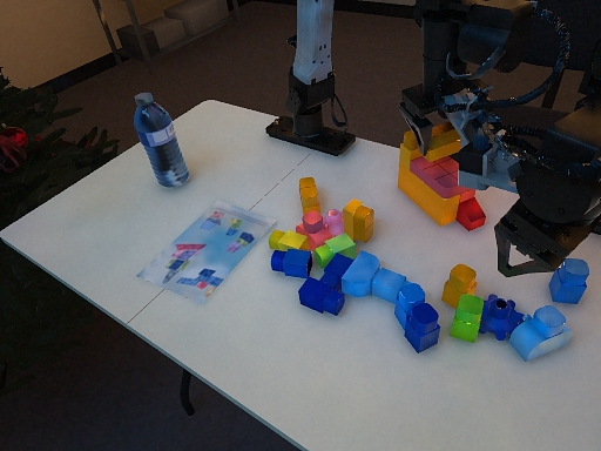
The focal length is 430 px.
Prompt: Estimate depth: the green block at x=464, y=314. I need it in cm. Roughly is fine.
Response: ~53 centimetres

Prompt: How far is the round light blue block at x=362, y=273 away from the light blue rectangular sheet at x=193, y=273 (cm)? Roughly is fine.
Response: ~27 centimetres

Prompt: Quick one: depth of the light blue rectangular sheet at x=193, y=273 (cm)? Roughly is fine.
Response: ~69 centimetres

Prompt: Depth reading at the yellow block at x=291, y=242 (cm)? Roughly is fine.
Response: ~68 centimetres

Prompt: closest to cam between the water bottle at x=154, y=136 and the surface at x=325, y=335?
Response: the surface at x=325, y=335

